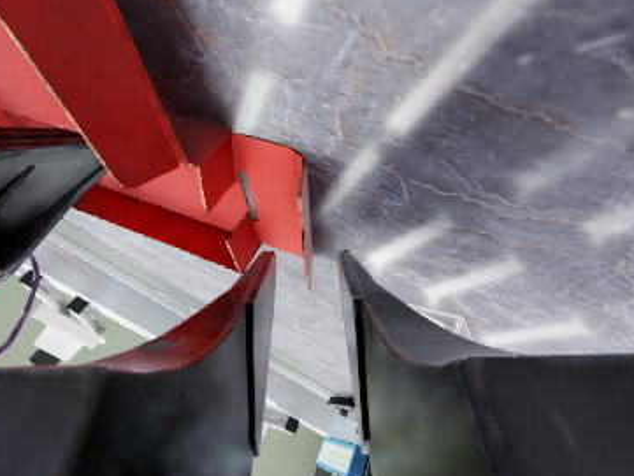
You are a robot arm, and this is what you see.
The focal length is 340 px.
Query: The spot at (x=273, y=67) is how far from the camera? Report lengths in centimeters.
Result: approx. 10.2 centimeters
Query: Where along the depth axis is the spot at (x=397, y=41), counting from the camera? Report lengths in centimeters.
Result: approx. 8.2 centimeters
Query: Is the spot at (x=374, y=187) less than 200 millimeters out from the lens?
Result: yes
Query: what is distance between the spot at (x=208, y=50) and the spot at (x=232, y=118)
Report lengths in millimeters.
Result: approx. 26 millimeters
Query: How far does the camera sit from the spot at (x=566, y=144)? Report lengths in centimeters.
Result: approx. 8.6 centimeters
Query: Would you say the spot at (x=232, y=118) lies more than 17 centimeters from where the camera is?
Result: no
